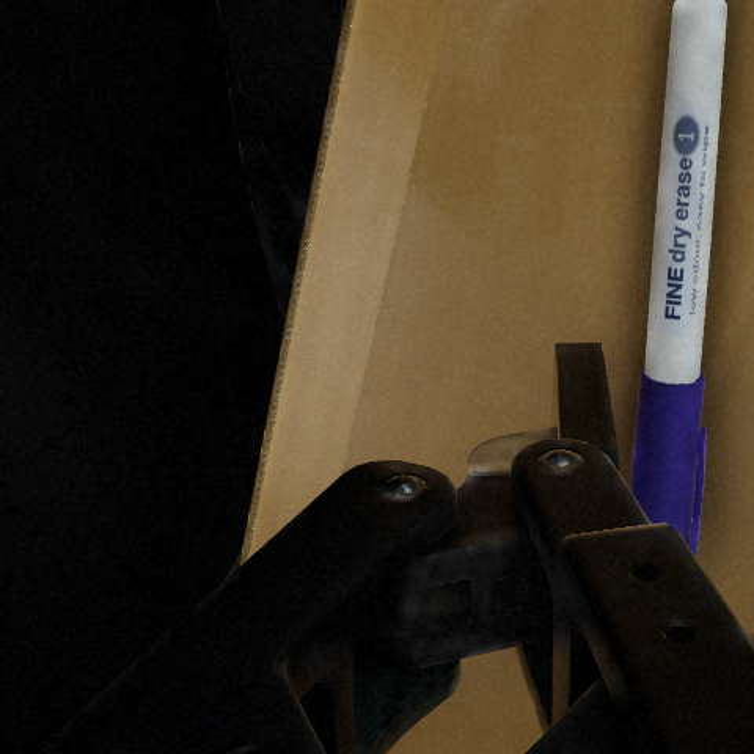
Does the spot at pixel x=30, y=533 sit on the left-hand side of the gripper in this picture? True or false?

True.

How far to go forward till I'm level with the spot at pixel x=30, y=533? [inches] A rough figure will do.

4 in.

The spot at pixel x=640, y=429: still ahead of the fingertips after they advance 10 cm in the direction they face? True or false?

False.

